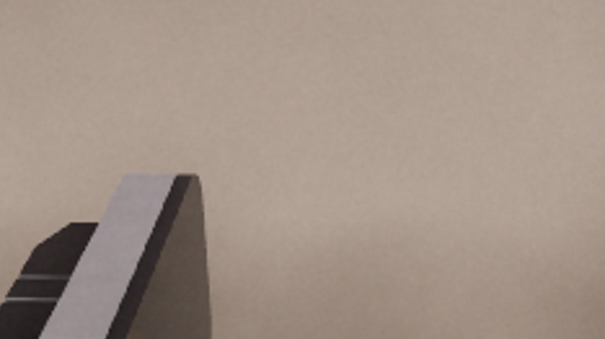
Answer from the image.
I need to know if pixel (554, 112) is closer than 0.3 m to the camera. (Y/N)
Y

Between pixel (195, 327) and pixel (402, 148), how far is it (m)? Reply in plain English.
The distance is about 0.055 m.

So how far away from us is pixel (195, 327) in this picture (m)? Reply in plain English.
0.138 m or so.

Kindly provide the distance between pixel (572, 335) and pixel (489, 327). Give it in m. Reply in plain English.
Somewhere around 0.011 m.

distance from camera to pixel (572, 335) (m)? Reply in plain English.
The depth is 0.181 m.

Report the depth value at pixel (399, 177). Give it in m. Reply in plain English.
0.185 m.

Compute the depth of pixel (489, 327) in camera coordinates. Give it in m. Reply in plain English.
Estimated at 0.182 m.

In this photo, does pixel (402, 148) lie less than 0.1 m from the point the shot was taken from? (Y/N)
N

